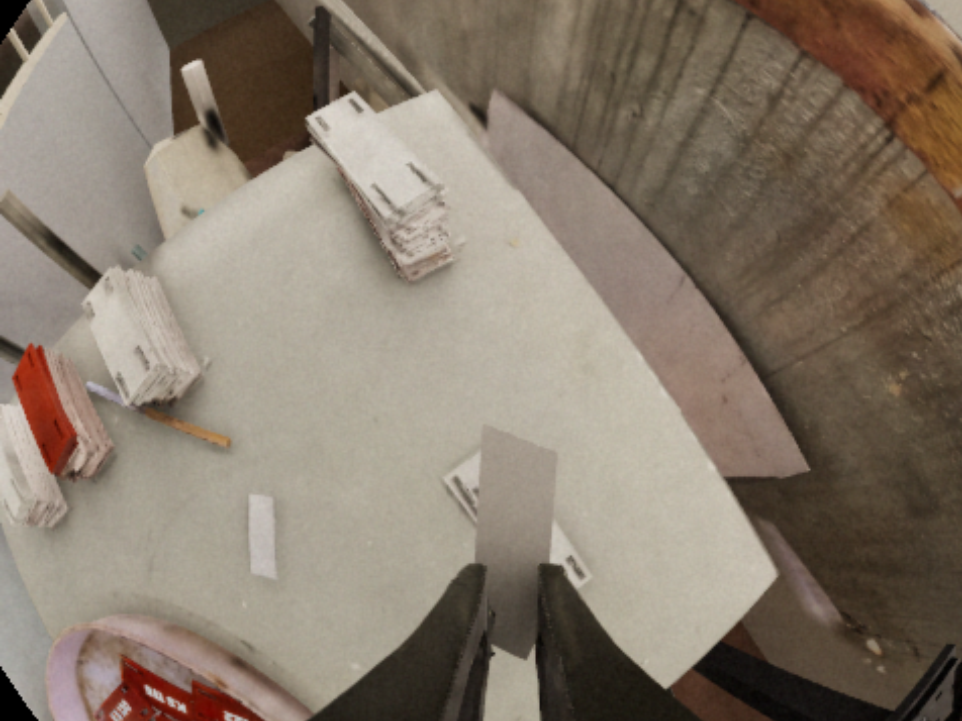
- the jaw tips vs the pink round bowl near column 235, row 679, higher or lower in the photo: Higher
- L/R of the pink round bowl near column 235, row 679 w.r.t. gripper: Left
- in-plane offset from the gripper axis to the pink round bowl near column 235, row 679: 13.4 cm to the left, then 11.5 cm down
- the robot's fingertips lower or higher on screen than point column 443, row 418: Lower
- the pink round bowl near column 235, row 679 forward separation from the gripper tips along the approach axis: 1.5 cm
